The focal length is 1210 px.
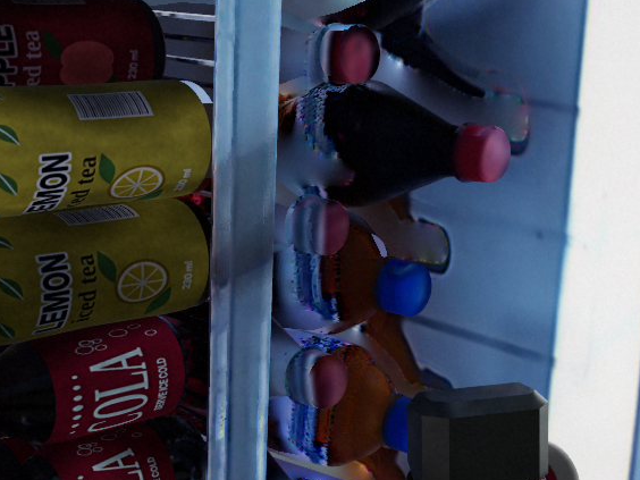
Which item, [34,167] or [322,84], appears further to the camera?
[322,84]

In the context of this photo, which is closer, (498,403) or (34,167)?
(34,167)

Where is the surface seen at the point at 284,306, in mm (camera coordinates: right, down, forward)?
(-22, 41, 732)

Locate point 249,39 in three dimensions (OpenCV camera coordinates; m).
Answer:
(-0.030, -0.086, 0.520)

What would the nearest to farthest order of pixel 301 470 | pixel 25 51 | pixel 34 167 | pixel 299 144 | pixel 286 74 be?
1. pixel 34 167
2. pixel 25 51
3. pixel 286 74
4. pixel 299 144
5. pixel 301 470

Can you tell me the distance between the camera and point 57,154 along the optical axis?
48.1cm

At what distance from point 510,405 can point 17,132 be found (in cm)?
24.0

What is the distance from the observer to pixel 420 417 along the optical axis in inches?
20.86

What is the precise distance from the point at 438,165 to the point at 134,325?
194mm

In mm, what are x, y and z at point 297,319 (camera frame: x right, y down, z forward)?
(-13, 48, 733)

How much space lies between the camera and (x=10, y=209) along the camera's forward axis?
0.482 m

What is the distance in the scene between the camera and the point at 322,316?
0.725 metres

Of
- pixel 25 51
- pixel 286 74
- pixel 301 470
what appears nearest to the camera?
pixel 25 51

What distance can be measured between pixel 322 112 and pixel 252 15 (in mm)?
179

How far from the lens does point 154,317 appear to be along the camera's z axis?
582 mm

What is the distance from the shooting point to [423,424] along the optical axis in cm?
52.8

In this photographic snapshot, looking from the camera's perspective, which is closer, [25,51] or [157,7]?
[25,51]

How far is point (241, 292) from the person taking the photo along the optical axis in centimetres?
54.5

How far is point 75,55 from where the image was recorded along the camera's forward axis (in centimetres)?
52.8

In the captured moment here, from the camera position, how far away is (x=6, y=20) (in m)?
0.508

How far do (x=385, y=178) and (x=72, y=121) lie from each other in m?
0.238

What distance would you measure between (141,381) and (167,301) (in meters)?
0.045

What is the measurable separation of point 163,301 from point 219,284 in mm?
26
